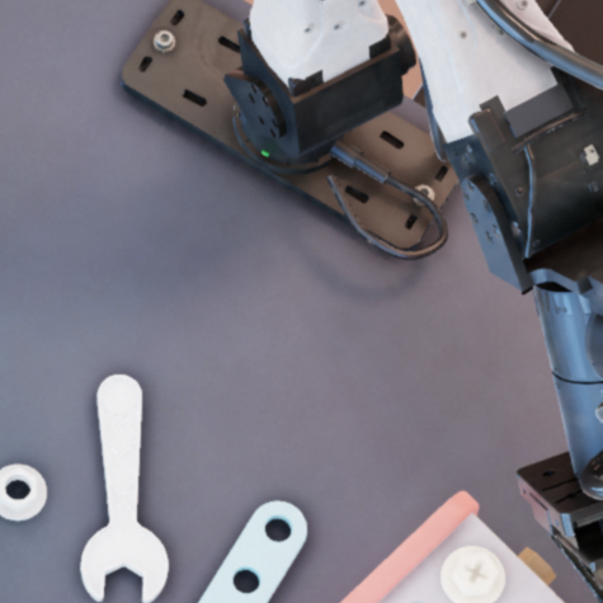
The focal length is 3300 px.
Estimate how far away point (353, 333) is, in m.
1.888
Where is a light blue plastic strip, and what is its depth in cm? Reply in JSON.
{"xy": [255, 560], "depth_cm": 183.8}
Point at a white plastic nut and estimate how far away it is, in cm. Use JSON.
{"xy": [34, 496], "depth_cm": 184.0}
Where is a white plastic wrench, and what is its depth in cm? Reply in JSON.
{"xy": [144, 549], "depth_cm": 184.0}
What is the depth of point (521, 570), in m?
1.691
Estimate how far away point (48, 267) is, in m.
1.894
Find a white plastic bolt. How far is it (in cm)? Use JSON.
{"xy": [470, 565], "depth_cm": 167.7}
